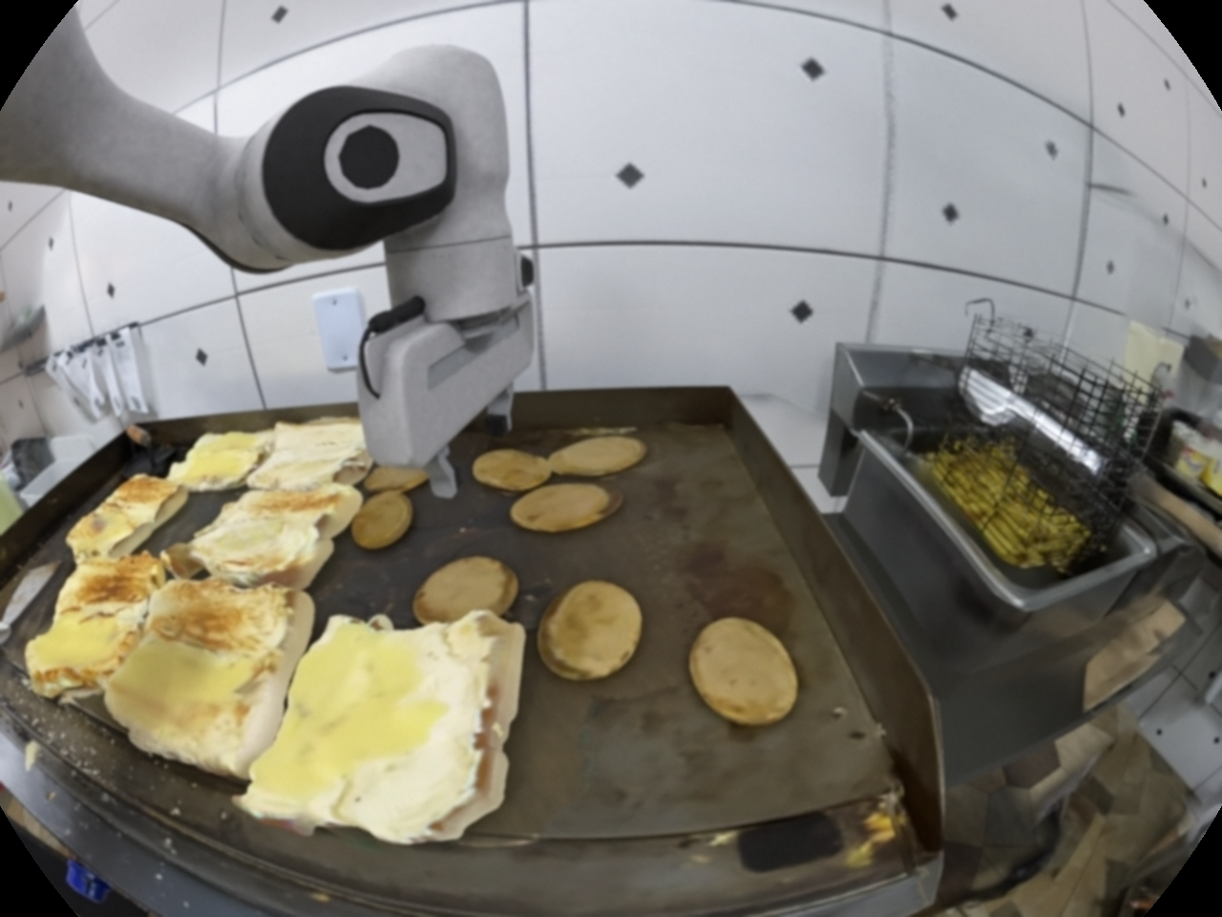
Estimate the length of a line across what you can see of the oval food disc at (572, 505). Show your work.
Actual span: about 10.5 cm
Edges: (510, 512), (621, 501)
Span in the image = sqrt((621 - 510)^2 + (512 - 501)^2) = 112 px
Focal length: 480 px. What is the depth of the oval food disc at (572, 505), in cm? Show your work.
Distance from the camera = focal length * actual span / span in the image = 480 * 10.5 / 112 = 45.0 cm
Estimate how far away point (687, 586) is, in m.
0.372
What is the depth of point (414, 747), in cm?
22.1
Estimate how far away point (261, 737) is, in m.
0.208
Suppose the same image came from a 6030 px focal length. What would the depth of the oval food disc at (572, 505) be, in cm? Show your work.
Distance from the camera = focal length * actual span / span in the image = 6030 * 10.5 / 112 = 565.3 cm
